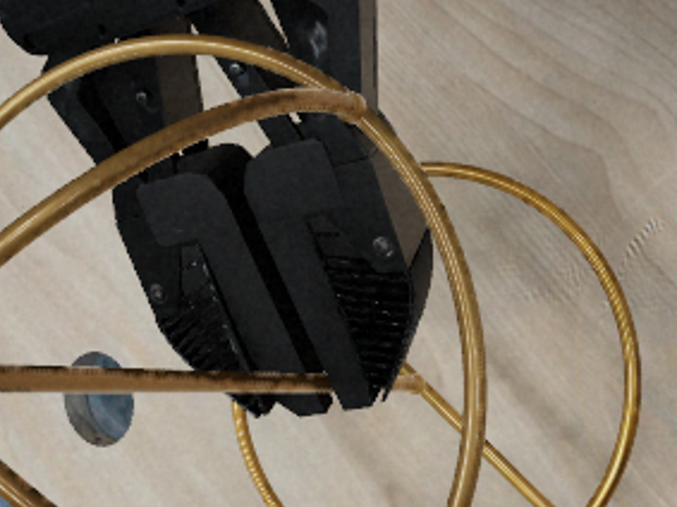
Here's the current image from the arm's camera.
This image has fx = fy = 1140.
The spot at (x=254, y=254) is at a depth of 32.2cm.
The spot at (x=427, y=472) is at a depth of 47.2cm.
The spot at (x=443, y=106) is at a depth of 46.3cm.
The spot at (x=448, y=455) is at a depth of 46.7cm.
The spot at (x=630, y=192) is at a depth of 42.5cm.
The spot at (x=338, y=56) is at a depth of 29.4cm.
